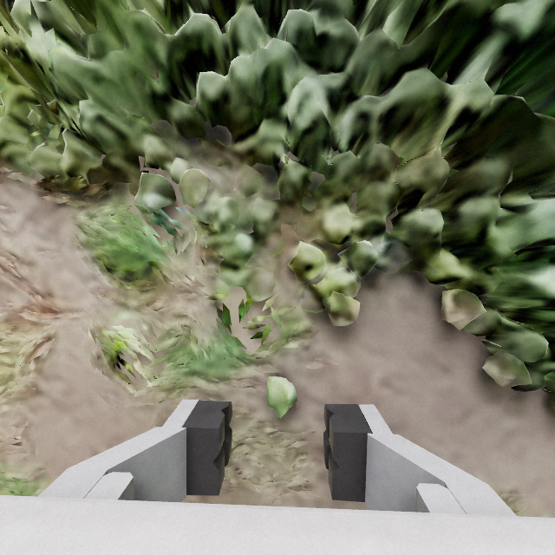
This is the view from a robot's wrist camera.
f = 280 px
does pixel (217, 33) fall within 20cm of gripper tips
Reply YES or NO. YES.
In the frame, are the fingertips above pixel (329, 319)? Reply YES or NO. NO.
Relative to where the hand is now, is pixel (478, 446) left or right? right
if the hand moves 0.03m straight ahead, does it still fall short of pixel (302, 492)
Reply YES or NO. NO.
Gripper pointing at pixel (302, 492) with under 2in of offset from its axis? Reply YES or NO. YES.
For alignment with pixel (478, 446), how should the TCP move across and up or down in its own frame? Move 7.7cm right and 2.1cm down.
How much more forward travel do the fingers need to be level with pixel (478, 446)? Still 2.1cm.
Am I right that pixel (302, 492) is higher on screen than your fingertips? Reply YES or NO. NO.
